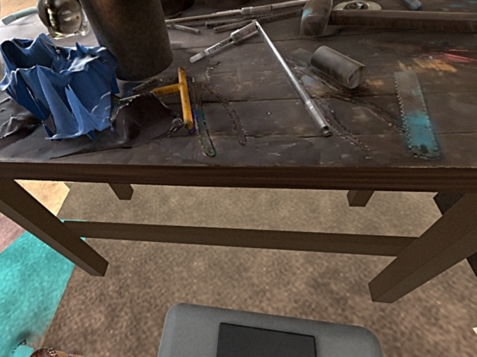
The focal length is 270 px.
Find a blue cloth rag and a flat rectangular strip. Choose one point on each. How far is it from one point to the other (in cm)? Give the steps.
Blue cloth rag: at (56, 90), depth ≈ 29.7 cm
Flat rectangular strip: at (423, 134), depth ≈ 23.4 cm
Difference in the image plane ≈ 36.1 cm
Depth difference = 29.7 - 23.4 = 6.3 cm
Straight-line distance = sqrt(difference in the image plane^2 + depth difference^2) = sqrt(36.1^2 + 6.3^2) = 36.6 cm
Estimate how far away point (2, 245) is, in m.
0.795
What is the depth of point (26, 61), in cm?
31.3
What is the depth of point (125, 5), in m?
0.298
